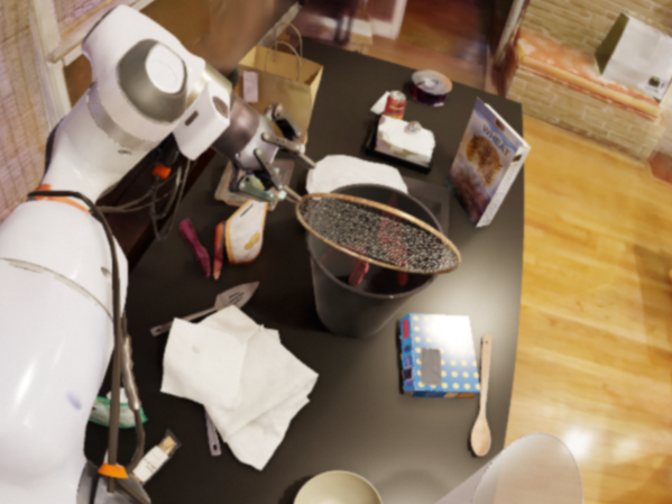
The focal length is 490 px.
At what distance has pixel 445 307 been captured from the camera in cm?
119.6

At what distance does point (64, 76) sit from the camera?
4.329 ft

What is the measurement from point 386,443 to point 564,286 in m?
1.675

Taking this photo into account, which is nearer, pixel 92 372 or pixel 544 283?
pixel 92 372

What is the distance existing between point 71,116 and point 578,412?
2118mm

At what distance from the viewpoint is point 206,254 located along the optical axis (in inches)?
46.33

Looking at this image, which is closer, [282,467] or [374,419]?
[282,467]

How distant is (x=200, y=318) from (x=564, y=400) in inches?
63.33

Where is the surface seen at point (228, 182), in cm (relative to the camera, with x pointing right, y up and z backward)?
(-28.1, 18.0, -124.8)

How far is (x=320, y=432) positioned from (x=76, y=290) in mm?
795

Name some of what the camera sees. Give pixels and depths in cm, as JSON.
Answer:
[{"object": "racket", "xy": [352, 280], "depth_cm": 115.4}, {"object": "white napkin", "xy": [202, 383], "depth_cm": 94.3}, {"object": "white translucent tall bin", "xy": [535, 498], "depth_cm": 74.5}, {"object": "white cloth", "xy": [255, 441], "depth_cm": 91.4}, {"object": "tall food carton", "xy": [499, 150], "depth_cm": 121.1}]

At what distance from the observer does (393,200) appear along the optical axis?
3.408 feet

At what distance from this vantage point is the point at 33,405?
21.2 cm

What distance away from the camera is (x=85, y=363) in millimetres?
251

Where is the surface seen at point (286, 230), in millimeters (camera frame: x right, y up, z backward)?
(-128, 55, -1264)

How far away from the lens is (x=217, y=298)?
1.109 m

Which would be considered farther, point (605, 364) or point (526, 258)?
point (526, 258)

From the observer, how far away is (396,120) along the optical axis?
152.2 cm
